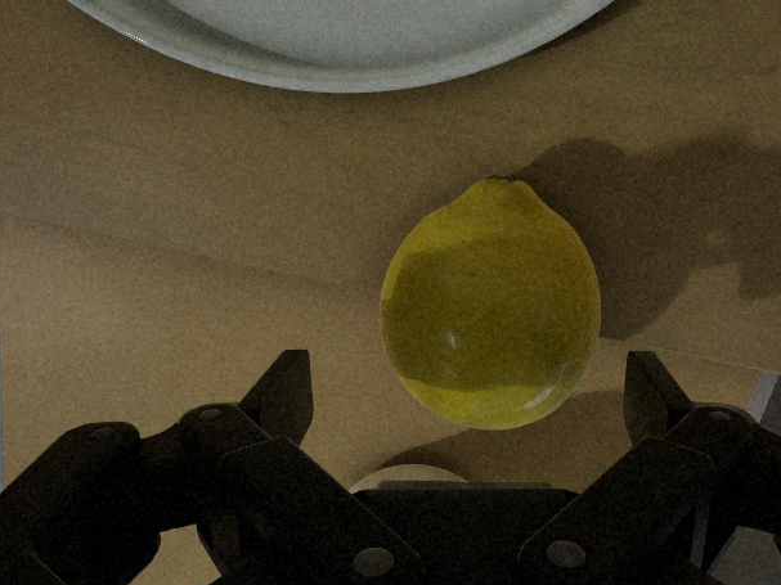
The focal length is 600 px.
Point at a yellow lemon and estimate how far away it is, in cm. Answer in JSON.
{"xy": [483, 315], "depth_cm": 15.2}
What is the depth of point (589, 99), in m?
0.194
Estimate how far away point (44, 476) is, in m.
0.097
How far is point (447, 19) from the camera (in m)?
0.181
